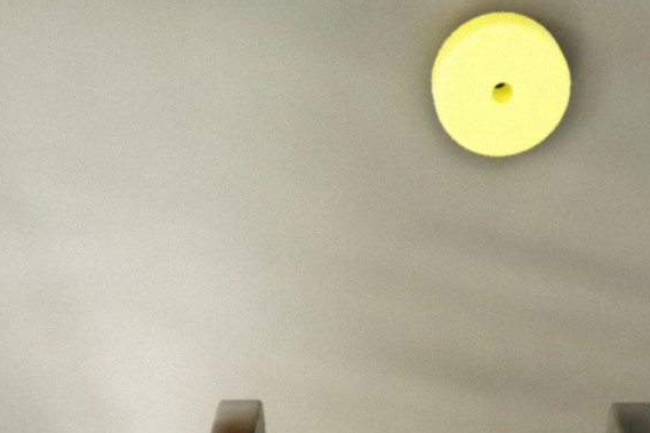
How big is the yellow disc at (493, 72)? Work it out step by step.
True size ≈ 3.5 cm
Edges: (468, 21), (531, 147)
Size in pixels = sqrt((531 - 468)^2 + (147 - 21)^2) = 141 px
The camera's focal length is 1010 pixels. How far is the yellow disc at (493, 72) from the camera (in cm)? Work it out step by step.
Distance = focal length * true size / size in pixels = 1010 * 3.5 / 141 = 25.1 cm
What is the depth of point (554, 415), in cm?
32.2
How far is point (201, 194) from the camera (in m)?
0.273
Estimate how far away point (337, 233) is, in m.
0.282
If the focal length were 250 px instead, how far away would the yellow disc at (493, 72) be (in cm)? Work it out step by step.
Distance = focal length * true size / size in pixels = 250 * 3.5 / 141 = 6.2 cm
